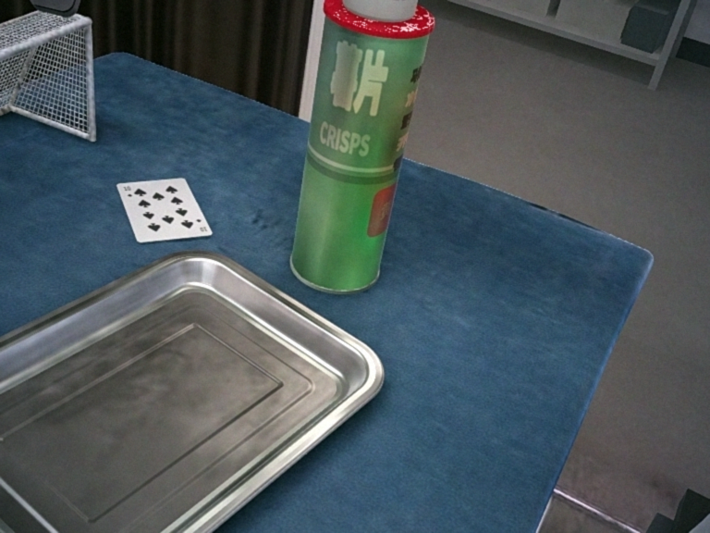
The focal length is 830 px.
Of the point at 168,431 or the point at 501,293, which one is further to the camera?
the point at 501,293

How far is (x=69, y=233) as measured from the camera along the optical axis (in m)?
0.62

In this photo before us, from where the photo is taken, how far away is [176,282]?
0.58 m

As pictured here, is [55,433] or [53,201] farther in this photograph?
[53,201]

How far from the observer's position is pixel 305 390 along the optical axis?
52.1cm

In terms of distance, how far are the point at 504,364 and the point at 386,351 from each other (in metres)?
0.08

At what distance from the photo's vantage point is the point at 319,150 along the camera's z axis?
1.818 ft

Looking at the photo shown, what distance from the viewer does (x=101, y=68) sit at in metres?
0.85

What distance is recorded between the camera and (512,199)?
766mm

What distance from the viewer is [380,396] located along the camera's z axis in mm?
531

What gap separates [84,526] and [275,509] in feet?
0.32

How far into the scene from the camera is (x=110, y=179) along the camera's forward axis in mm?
687

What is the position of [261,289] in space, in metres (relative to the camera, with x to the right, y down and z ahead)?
(-0.064, 0.015, 0.570)

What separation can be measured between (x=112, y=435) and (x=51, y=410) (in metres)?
0.04

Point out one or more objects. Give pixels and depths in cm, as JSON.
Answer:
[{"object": "green can", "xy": [373, 80], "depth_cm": 51.3}, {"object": "white mesh rack", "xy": [59, 31], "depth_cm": 64.2}, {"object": "white playing card", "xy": [167, 209], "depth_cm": 66.0}]

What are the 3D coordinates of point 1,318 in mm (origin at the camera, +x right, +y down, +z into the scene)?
(-226, 33, 534)

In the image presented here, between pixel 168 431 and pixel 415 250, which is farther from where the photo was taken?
pixel 415 250

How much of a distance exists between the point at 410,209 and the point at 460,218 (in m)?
0.04
